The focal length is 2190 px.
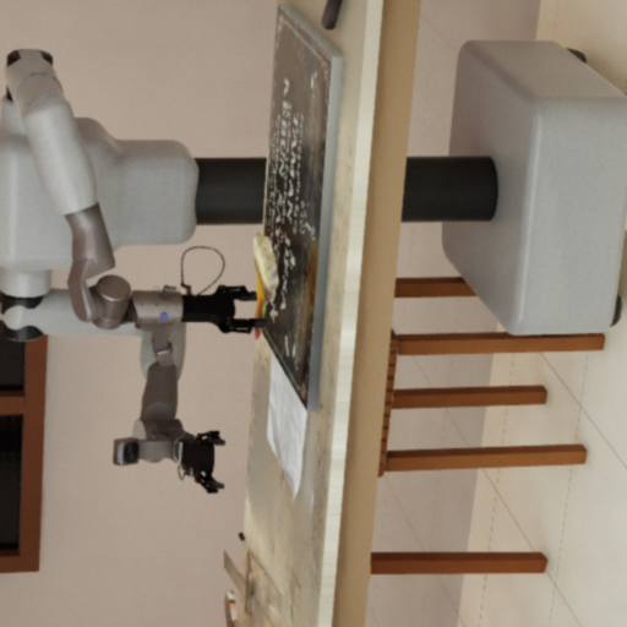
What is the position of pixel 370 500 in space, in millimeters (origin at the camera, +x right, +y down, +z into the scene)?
(98, 320, 3761)

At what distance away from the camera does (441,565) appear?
4.694 metres

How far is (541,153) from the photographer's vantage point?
4084mm

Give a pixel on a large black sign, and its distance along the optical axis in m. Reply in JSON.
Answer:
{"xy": [300, 58], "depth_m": 3.727}

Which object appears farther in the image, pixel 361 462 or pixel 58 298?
pixel 58 298

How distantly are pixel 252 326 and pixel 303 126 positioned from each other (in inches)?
14.61

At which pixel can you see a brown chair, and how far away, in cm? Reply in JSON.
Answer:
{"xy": [443, 566], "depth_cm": 469.8}

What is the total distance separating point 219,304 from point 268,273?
148mm

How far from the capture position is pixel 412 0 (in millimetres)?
3436

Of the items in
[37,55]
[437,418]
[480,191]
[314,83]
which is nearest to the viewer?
[314,83]

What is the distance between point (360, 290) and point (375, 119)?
294 millimetres

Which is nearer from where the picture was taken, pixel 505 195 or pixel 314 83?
pixel 314 83

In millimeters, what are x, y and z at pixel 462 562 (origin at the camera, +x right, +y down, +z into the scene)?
(319, 535, 4711)

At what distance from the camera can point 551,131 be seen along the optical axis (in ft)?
13.363

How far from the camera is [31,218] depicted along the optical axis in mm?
4041

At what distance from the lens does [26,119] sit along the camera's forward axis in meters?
3.734

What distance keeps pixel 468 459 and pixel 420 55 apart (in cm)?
154.0

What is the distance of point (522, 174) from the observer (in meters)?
4.136

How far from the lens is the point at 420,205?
4.249 metres
